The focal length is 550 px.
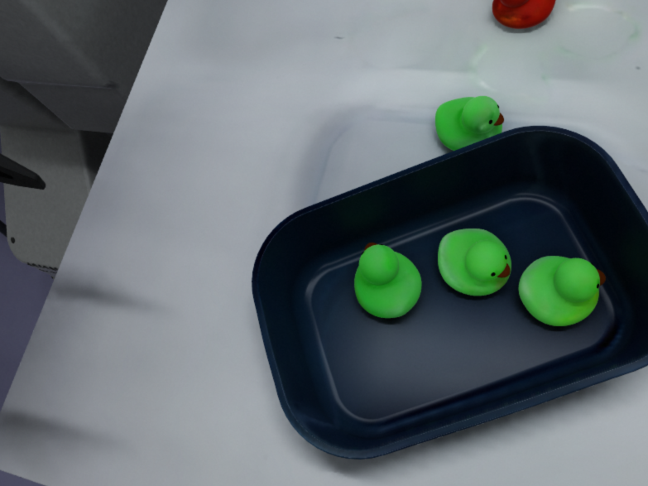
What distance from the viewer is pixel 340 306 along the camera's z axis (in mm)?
412

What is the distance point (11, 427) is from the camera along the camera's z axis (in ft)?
1.441

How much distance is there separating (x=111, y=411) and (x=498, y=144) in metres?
0.348

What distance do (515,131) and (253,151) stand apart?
0.225 meters

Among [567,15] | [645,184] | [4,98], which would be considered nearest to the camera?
[645,184]

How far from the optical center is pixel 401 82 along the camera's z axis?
47.6cm

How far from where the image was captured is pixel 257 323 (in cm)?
42.5

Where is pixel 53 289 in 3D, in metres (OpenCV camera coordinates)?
(-0.236, 0.040, 0.478)

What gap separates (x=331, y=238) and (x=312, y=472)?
0.537ft

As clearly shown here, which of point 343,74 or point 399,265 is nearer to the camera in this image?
point 399,265

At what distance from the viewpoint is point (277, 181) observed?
467mm

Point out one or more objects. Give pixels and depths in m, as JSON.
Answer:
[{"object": "green rubber duck", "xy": [394, 281], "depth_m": 0.385}]

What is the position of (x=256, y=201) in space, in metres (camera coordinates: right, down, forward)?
(-0.057, -0.035, 0.464)

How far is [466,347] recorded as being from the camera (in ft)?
1.251

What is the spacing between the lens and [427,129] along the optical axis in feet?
1.487

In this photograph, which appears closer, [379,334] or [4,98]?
[379,334]

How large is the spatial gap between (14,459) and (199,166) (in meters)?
0.277

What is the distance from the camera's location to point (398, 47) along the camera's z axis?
490 millimetres
